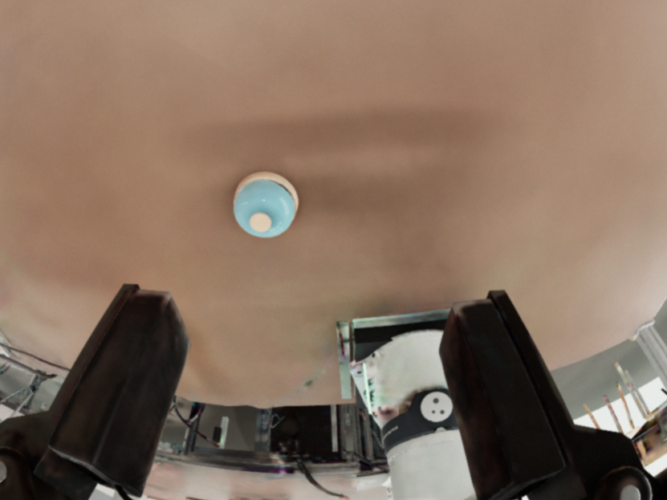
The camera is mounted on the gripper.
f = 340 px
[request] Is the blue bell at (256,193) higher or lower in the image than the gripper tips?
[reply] Higher.
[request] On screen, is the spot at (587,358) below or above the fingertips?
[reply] Below.
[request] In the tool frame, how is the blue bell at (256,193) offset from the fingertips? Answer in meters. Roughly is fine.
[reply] left: 0.06; down: 0.07; forward: 0.21
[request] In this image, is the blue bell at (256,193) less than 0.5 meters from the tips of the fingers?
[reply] Yes.
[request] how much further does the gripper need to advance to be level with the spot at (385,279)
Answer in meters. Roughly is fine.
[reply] 0.24
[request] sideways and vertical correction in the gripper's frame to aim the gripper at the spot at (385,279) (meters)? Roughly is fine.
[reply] right: 0.07; down: 0.20
